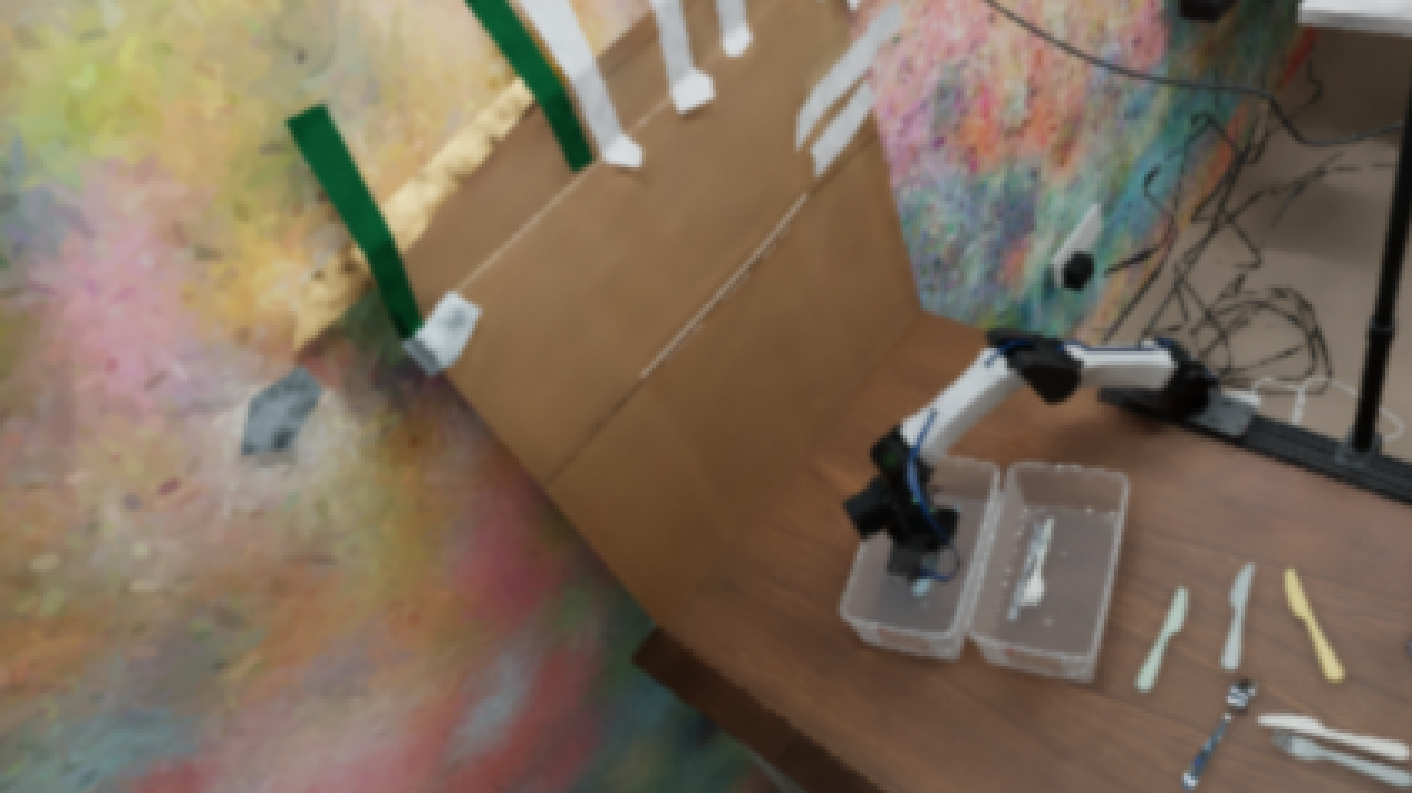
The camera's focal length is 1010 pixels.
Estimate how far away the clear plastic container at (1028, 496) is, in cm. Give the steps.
True size ≈ 32.5 cm
Edge pixels: (1026, 668), (1067, 465)
Size in the image = √((1067 - 1026)² + (668 - 465)²) = 207 px
Distance = focal length · true size / size in the image = 1010 · 32.5 / 207 = 158.6 cm
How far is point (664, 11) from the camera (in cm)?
129.4
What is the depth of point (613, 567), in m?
1.579
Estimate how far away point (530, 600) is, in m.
1.489
